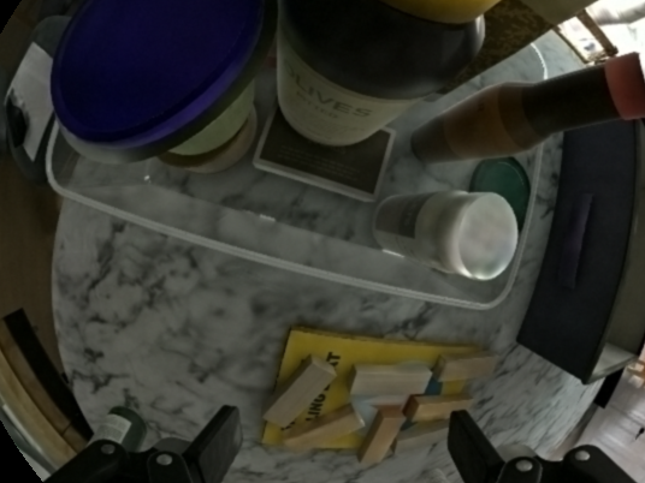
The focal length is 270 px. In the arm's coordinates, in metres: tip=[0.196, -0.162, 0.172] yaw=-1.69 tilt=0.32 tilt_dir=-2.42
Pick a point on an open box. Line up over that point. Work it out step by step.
Open box: pixel (616, 233)
Spot straight below the gripper: (312, 318)
Offset right in the image ≈ 0.279 m
Offset up in the image ≈ 0.070 m
Image right, in the arm's axes = (cos(yaw), sin(yaw)) = (cos(-1.69), sin(-1.69)) = (-0.119, -0.993)
Image up, in the arm's axes = (-sin(yaw), cos(yaw)) = (0.993, -0.119)
Move = offset right × image right + offset up × image up = 0.279 × (-0.119, -0.993) + 0.070 × (0.993, -0.119) = (0.036, -0.285) m
Target = tip + move = (0.196, -0.162) + (0.036, -0.285) = (0.232, -0.447) m
Length of the move = √(0.036² + (-0.285)²) = 0.287 m
Lined up to begin with (within 0.02 m)? 0.287 ≥ 0.02, so no
